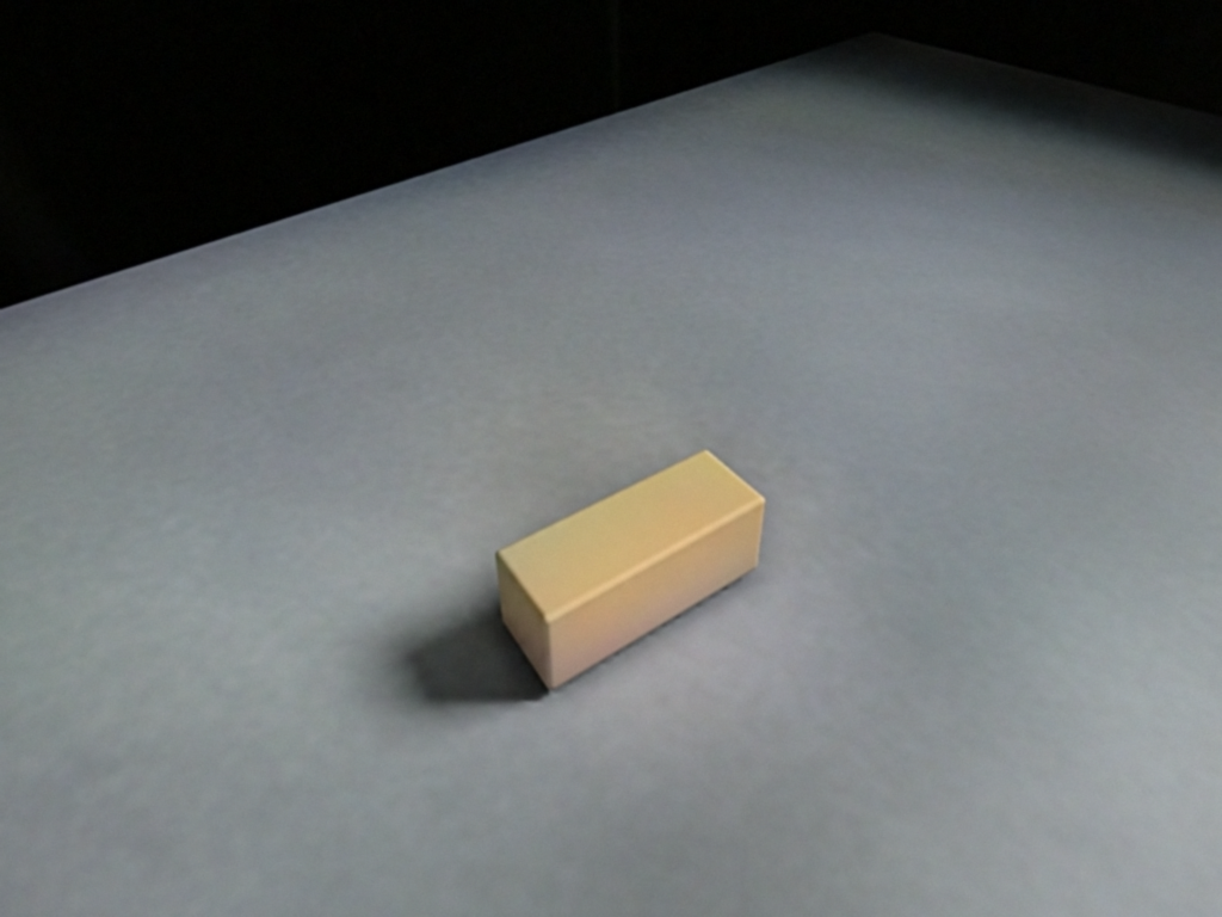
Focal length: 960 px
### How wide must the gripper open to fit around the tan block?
3.0 centimeters

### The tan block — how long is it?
6.1 centimeters

